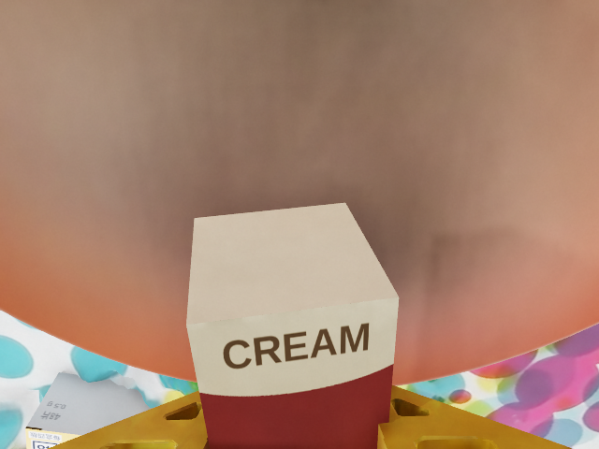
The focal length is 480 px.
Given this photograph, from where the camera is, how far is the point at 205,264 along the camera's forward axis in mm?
70

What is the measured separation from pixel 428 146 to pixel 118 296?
0.101 metres

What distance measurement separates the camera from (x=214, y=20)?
0.110 meters

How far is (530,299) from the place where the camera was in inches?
5.80

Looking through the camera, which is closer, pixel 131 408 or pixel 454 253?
pixel 454 253

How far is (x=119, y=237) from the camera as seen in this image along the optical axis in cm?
13.6

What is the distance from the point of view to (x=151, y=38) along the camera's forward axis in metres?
0.111

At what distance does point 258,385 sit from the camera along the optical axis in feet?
0.213

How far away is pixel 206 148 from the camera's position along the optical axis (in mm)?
124

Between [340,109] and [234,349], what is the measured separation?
0.076 meters

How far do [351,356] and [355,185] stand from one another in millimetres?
71

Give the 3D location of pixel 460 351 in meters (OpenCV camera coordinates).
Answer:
(0.053, 0.042, 0.157)

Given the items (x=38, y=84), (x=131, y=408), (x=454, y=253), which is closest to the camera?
(x=38, y=84)

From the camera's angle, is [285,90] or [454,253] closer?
[285,90]

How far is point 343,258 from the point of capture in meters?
0.070

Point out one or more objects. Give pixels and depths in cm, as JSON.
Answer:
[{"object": "dark red small box", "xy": [277, 361], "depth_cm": 6.3}]

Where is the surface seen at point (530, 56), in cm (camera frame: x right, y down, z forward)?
(5.5, -4.0, 11.4)
